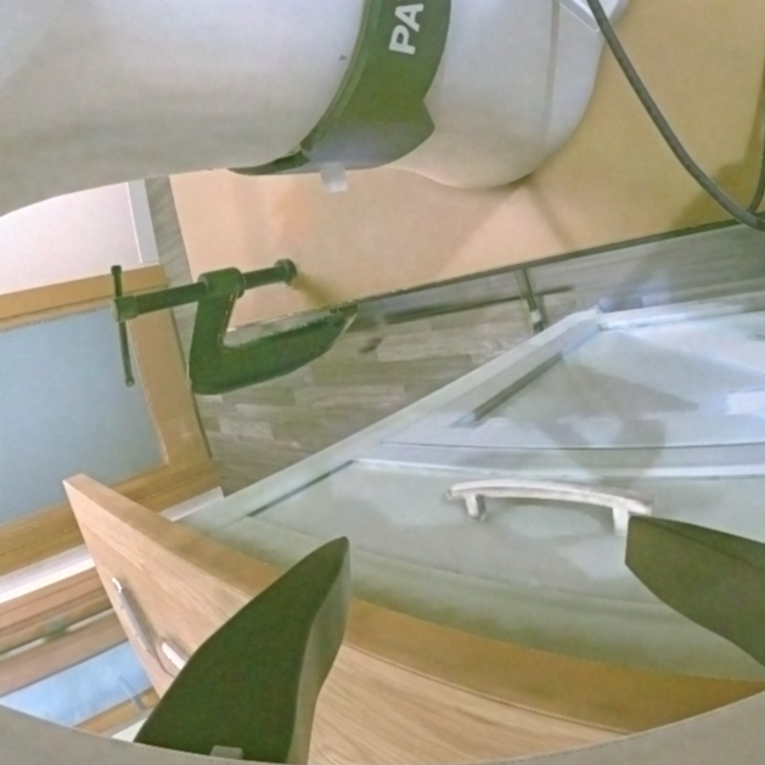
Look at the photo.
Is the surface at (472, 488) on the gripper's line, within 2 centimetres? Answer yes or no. no
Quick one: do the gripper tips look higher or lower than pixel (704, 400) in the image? lower
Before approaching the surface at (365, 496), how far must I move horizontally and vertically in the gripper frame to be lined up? left by 4.3 centimetres, then down by 5.3 centimetres
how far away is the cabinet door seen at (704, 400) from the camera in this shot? roughly 41.4 centimetres
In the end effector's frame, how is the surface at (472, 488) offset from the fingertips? right by 2.5 centimetres, then down by 2.4 centimetres, then forward by 17.6 centimetres
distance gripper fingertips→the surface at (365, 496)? roughly 27.5 centimetres
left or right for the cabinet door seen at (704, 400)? right
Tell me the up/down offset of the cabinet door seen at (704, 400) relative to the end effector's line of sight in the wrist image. up by 1.2 centimetres
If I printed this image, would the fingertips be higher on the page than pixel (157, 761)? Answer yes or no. yes
